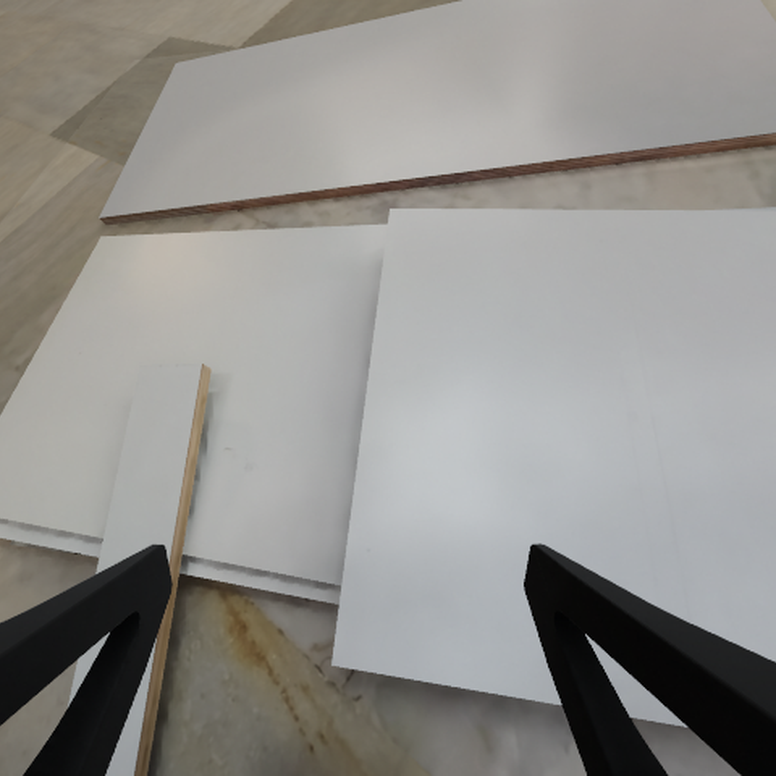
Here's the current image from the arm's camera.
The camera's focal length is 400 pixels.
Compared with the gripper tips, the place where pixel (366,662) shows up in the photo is lower.
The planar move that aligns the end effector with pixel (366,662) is 0.4 in to the right and 9.3 in down.
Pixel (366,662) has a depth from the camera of 12.7 in.
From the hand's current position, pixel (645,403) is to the right.
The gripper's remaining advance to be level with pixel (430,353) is 13.4 in.
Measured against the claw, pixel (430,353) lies right.
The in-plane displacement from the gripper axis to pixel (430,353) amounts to 3.3 in to the right and 1.3 in down.
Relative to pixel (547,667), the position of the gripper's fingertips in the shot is higher.
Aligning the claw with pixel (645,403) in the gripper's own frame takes 11.1 in to the right and 2.6 in down.
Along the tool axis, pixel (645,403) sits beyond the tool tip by 11.0 in.
